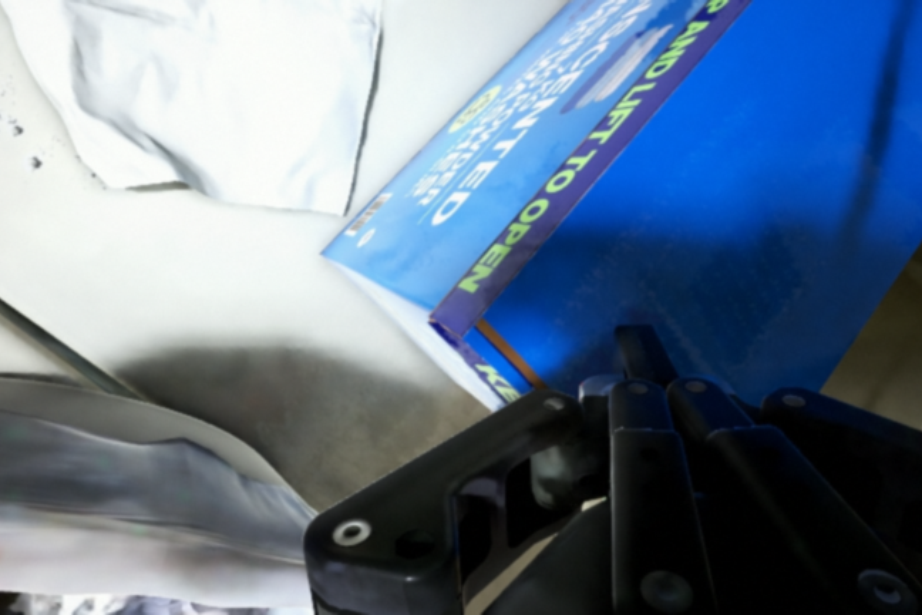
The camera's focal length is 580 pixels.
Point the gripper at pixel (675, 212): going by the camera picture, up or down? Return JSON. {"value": "up"}
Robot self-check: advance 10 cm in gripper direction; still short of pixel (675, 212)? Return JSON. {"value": false}
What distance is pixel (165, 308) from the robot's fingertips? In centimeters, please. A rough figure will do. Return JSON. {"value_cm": 34}
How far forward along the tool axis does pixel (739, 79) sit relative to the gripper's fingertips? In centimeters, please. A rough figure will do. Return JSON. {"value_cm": 7}
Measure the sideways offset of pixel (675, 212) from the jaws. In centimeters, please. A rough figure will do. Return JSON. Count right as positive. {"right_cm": 2}
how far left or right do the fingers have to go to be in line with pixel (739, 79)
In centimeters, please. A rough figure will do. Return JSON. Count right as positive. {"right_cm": 4}
